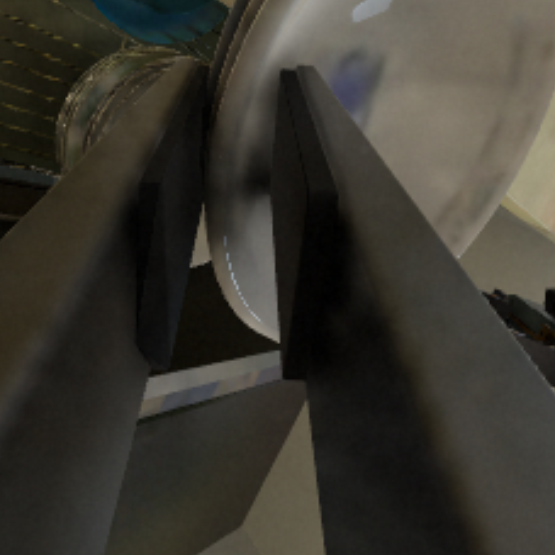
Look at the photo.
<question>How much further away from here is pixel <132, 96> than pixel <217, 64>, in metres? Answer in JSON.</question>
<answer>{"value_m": 0.260}</answer>
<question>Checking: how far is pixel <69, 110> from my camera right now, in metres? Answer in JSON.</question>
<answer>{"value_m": 0.357}</answer>
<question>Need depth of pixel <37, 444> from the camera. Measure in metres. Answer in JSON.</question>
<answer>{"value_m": 0.026}</answer>
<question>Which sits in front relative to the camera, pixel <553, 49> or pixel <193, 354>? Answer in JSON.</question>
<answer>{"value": "pixel <553, 49>"}</answer>
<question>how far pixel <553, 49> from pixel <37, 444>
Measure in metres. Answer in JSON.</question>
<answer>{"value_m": 0.129}</answer>
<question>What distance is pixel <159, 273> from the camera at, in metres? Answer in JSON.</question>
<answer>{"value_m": 0.046}</answer>
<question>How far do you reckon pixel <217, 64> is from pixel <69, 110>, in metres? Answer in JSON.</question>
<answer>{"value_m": 0.374}</answer>
